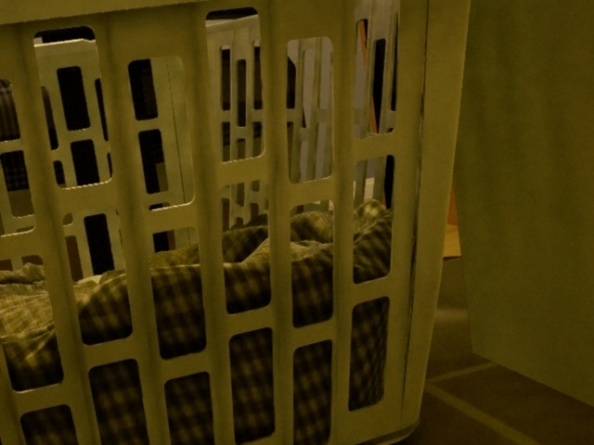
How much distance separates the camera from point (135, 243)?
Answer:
382 mm
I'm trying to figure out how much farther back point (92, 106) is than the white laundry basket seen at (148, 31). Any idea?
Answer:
519 mm
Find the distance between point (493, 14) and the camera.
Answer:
520 mm
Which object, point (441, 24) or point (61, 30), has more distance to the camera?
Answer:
point (61, 30)
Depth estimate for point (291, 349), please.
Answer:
427 mm
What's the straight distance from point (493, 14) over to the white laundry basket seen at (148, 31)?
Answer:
240 mm
